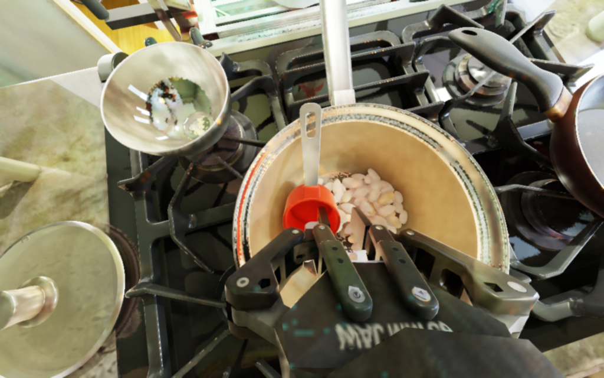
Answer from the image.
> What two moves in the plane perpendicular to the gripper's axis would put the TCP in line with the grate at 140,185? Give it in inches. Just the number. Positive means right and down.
[-9.6, -0.4]
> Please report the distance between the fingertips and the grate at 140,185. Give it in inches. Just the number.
9.9
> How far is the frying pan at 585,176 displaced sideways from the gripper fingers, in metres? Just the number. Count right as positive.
0.252
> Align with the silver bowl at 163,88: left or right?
left
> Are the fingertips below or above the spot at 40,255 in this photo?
above
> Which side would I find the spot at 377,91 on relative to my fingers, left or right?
right
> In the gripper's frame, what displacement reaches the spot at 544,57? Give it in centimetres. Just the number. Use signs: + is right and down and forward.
[35.7, -19.1, 18.6]
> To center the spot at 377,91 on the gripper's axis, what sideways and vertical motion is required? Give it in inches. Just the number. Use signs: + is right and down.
[3.7, -5.6]
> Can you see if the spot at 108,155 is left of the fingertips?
yes
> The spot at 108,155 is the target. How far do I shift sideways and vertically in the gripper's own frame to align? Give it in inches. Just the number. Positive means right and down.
[-13.3, -1.6]
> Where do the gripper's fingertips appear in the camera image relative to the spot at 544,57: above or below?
below
